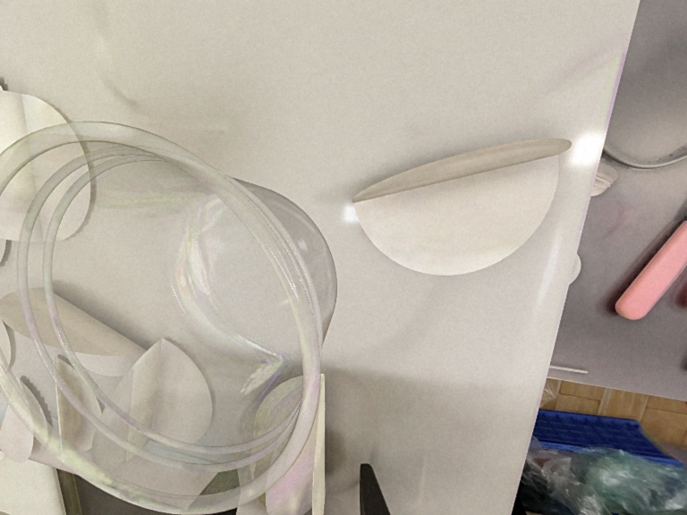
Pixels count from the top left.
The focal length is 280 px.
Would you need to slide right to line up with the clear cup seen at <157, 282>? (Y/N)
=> N
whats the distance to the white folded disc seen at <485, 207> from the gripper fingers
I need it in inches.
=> 3.9 inches
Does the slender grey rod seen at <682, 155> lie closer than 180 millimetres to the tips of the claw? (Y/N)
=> N
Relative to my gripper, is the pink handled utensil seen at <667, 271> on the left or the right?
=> right
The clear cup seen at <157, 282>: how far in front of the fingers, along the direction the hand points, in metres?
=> 0.025 metres
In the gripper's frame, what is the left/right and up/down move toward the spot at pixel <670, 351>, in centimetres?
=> right by 37.8 centimetres, down by 10.0 centimetres
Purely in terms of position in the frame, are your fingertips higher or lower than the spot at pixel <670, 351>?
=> lower
